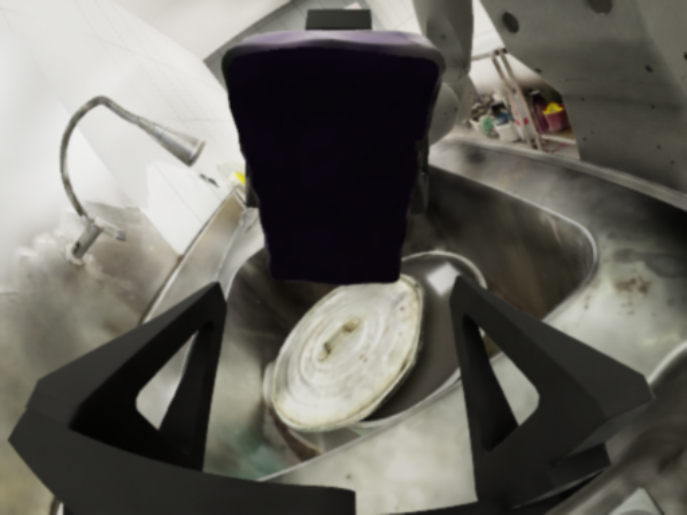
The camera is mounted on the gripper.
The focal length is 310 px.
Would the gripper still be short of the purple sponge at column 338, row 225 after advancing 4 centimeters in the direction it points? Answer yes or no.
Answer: No
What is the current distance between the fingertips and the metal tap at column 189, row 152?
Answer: 37 centimeters
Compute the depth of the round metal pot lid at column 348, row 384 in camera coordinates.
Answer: 47 centimeters
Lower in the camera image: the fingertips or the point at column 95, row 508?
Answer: The point at column 95, row 508
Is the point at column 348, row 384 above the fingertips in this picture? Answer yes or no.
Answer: No
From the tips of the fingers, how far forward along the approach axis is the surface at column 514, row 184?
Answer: 26 centimeters
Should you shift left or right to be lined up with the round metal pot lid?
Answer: Right
